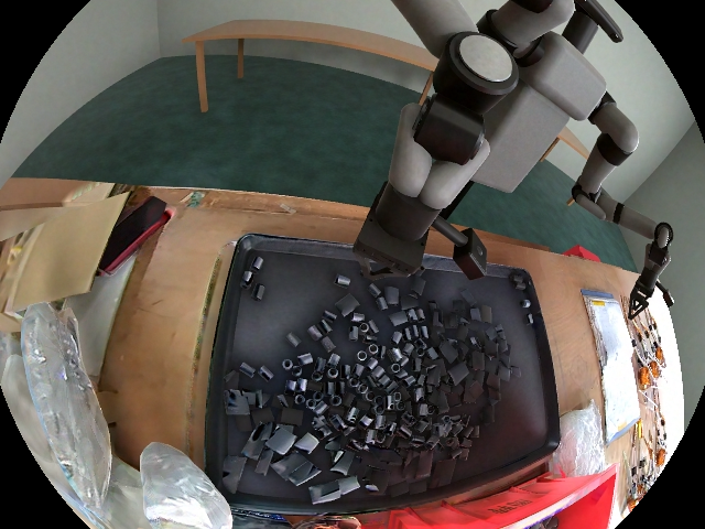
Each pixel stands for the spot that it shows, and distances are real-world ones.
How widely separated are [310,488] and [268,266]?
12.84 inches

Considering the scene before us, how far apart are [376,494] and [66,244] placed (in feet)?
1.938

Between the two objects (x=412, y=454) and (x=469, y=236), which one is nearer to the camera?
(x=469, y=236)

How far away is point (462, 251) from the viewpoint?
0.801 feet

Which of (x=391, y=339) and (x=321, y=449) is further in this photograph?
(x=391, y=339)

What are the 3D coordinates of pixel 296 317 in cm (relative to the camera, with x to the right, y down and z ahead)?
(-7.9, 7.6, 35.5)

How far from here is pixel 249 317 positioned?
13.29 inches

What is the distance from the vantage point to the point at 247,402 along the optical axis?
0.883 ft

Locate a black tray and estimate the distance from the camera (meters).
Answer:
[296,309], 0.361 meters

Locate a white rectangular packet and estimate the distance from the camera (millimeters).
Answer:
(616, 379), 415 millimeters

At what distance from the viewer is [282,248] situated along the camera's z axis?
0.400 metres

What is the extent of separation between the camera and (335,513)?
0.680ft

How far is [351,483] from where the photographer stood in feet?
0.810

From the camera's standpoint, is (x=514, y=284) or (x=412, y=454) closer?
(x=412, y=454)

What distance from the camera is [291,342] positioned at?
0.325 meters

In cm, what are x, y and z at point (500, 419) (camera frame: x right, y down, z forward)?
(25.2, 26.3, 33.0)

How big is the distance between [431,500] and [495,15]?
2.497ft

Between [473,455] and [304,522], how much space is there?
26.6 centimetres

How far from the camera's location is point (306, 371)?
31.9 centimetres
